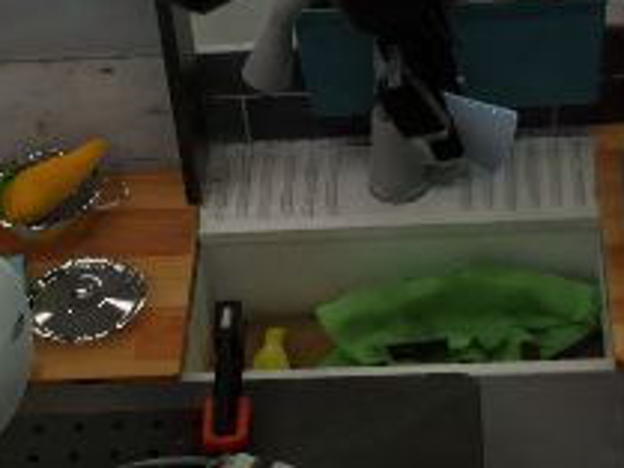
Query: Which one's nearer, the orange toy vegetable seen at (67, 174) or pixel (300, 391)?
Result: pixel (300, 391)
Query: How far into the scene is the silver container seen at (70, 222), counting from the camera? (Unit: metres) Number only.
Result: 1.65
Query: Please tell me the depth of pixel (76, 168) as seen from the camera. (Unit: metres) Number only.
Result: 1.66
